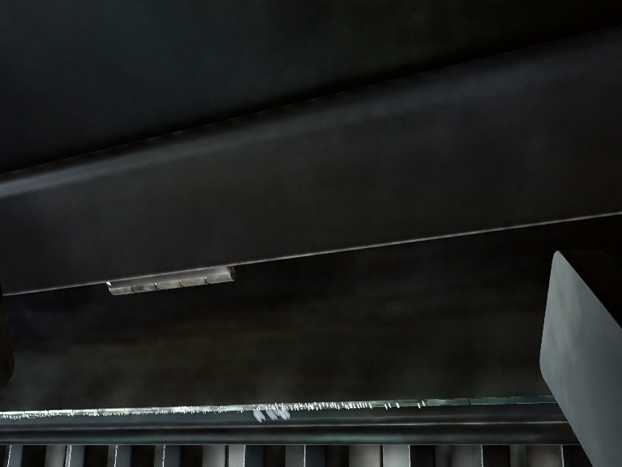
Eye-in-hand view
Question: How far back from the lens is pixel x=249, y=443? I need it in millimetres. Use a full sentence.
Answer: Pixel x=249, y=443 lies at roughly 289 mm from the camera.

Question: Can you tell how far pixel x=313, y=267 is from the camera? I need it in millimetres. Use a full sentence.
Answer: In camera coordinates, pixel x=313, y=267 has a depth of 185 mm.

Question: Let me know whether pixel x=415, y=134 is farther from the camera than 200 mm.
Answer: no

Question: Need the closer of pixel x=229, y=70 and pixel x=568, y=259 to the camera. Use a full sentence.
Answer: Between pixel x=229, y=70 and pixel x=568, y=259, the one more in the foreground is pixel x=568, y=259.

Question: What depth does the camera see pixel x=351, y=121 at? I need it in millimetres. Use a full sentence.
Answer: The depth of pixel x=351, y=121 is 149 mm.

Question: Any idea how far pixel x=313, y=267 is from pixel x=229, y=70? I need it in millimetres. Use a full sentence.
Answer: Taking depth into account, pixel x=313, y=267 and pixel x=229, y=70 are 53 mm apart.

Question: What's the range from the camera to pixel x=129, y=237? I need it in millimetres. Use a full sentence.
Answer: From where the picture was taken, pixel x=129, y=237 is about 188 mm away.

